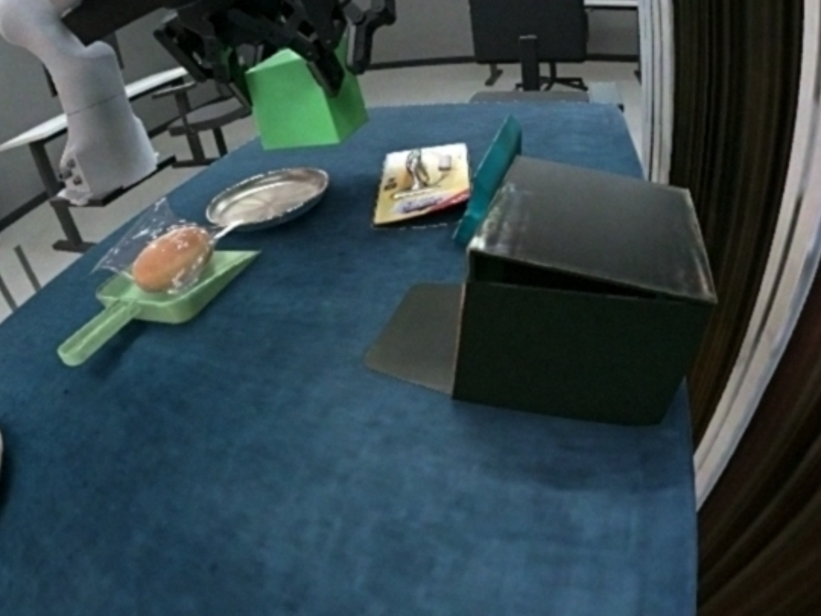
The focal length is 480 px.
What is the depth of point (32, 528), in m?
0.176
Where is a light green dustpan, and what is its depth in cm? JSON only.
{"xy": [187, 306], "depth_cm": 32.7}
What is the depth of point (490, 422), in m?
0.225
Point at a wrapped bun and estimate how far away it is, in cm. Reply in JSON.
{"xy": [161, 245], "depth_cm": 35.9}
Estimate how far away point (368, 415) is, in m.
0.239
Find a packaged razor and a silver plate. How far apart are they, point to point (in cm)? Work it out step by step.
Packaged razor: pixel (435, 177), depth ≈ 47.3 cm
Silver plate: pixel (262, 209), depth ≈ 48.8 cm
Difference across the image ≈ 18.5 cm
Depth difference = 48.8 - 47.3 = 1.5 cm
Total distance = √(difference across the image² + depth difference²) = √(18.5² + 1.5²) = 18.6 cm
